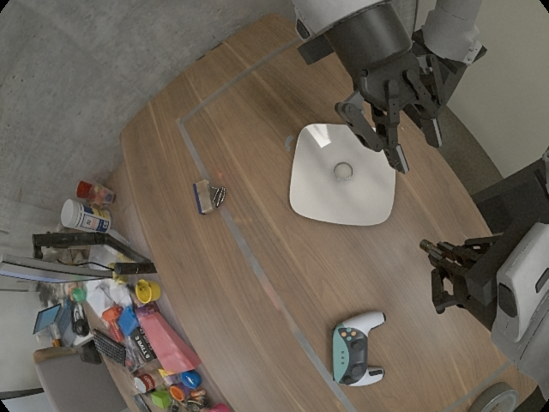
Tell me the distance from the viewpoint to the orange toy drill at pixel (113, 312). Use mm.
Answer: Roughly 682 millimetres.
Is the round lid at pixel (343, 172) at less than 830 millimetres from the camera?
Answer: Yes
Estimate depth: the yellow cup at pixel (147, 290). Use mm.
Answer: I'd estimate 695 millimetres.
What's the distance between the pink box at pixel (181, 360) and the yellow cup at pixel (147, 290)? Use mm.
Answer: Best guess: 275 millimetres.
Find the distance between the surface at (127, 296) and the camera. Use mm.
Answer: Around 729 millimetres.
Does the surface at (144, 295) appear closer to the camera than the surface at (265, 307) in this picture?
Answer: No
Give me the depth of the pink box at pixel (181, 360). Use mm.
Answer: That's 558 millimetres.
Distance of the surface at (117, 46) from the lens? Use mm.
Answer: Roughly 463 millimetres.
